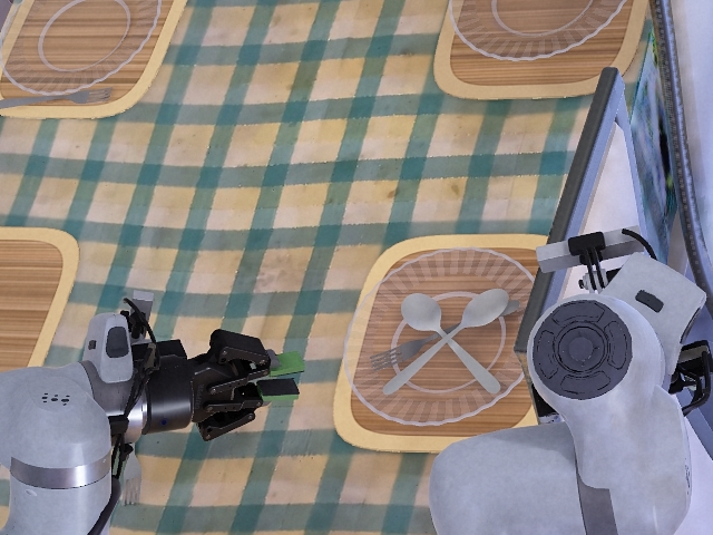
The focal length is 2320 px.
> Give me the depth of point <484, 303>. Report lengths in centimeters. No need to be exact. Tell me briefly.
Estimated at 248 cm.
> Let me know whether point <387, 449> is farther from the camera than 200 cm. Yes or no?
yes
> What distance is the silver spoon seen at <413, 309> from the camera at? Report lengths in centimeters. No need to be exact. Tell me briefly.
Close to 251 cm.
